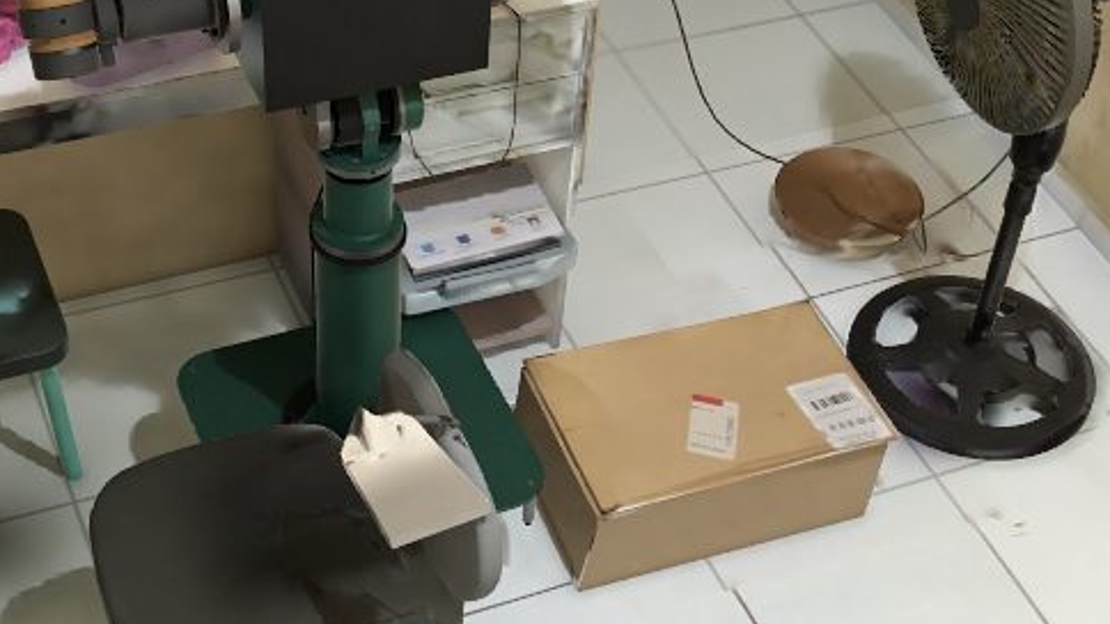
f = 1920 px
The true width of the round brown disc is 0.3 metres.
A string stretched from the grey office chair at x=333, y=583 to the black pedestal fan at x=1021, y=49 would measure 1.3 metres.
